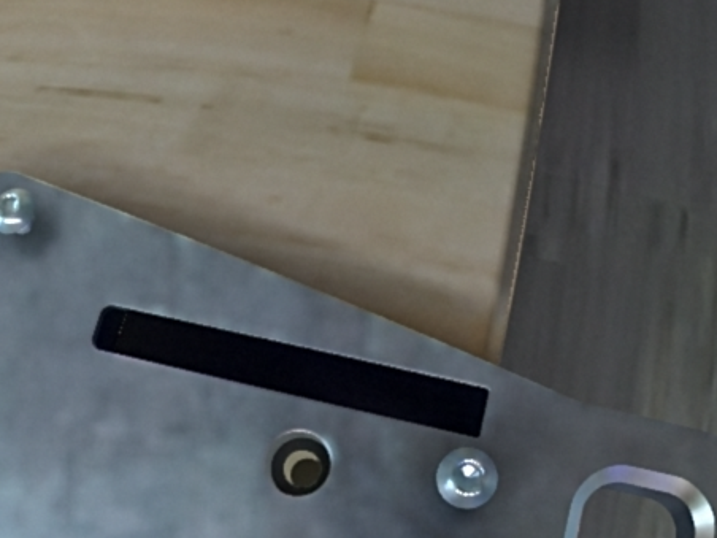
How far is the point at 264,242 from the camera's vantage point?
0.704 feet

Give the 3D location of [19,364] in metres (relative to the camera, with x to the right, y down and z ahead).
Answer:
(-0.085, 0.022, 0.183)

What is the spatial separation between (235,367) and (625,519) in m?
0.820

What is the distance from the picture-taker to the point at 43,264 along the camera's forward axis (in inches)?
7.60

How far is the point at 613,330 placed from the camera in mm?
961

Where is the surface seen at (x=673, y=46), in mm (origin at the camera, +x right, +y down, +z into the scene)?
(487, -355, 1129)

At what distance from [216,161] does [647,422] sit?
0.453ft

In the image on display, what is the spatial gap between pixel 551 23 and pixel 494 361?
0.114 metres

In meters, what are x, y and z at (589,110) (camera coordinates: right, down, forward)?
(0.331, -0.233, 1.086)

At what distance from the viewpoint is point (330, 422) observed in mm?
174

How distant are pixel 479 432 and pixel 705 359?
879 mm

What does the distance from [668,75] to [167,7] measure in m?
1.031

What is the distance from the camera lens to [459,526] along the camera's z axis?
6.45 inches

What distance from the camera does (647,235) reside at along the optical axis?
100.9 centimetres

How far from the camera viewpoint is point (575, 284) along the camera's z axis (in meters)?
0.986

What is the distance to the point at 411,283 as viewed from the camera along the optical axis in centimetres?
20.8

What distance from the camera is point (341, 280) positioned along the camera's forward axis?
0.686 feet
